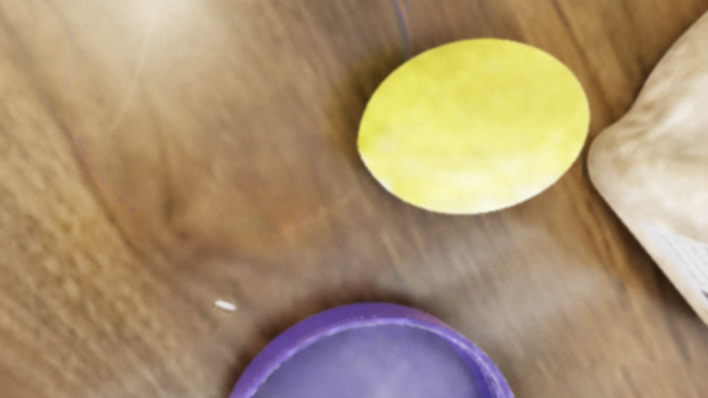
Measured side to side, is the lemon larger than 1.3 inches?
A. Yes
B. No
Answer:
A
